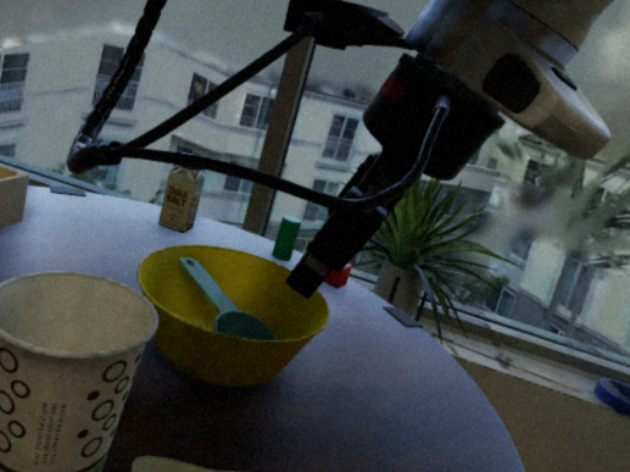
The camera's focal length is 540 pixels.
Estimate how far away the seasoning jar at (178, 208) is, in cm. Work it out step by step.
Physical size ≈ 9.3 cm
Edges: (174, 230), (188, 168)
Apparent size = √((188 - 174)² + (230 - 168)²) = 64 px
Distance from the camera = focal length × physical size / apparent size = 540 × 9.3 / 64 = 78.5 cm
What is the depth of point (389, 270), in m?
1.11
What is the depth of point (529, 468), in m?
1.10
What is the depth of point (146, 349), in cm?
47.0
